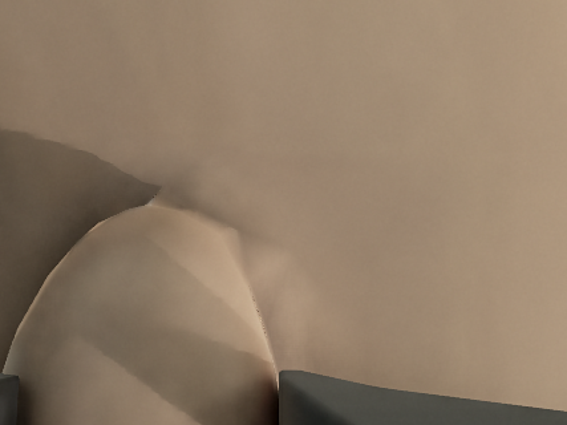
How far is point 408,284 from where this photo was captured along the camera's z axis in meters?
0.120

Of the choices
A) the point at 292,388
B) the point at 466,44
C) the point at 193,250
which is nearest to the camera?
the point at 292,388

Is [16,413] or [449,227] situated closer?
[16,413]

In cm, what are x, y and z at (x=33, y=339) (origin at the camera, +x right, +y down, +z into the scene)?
(-2.4, 1.2, 9.6)

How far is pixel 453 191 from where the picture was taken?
0.123m

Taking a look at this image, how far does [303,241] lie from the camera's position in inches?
4.71

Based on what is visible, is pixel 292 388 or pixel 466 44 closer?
pixel 292 388

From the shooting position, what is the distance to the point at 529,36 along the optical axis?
0.128 metres

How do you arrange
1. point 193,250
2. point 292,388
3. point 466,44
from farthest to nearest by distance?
point 466,44, point 193,250, point 292,388

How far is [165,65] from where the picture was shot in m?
0.121

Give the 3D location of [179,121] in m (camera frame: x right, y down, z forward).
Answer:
(-0.012, -0.011, 0.121)

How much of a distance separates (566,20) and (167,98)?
51 mm

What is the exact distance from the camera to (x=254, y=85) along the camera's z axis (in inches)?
4.80

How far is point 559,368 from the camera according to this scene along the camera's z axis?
122 mm

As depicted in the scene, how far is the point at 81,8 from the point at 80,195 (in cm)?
2.2

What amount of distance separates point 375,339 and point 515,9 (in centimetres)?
4.5

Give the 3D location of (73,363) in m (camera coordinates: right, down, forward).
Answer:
(-0.019, 0.014, 0.092)

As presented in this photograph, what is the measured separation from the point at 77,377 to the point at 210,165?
3.7cm

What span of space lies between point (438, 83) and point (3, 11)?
0.053 m

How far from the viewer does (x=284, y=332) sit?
0.117m

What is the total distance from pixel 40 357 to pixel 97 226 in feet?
0.062

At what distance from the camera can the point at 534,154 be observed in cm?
12.6

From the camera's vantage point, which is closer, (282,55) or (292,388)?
(292,388)
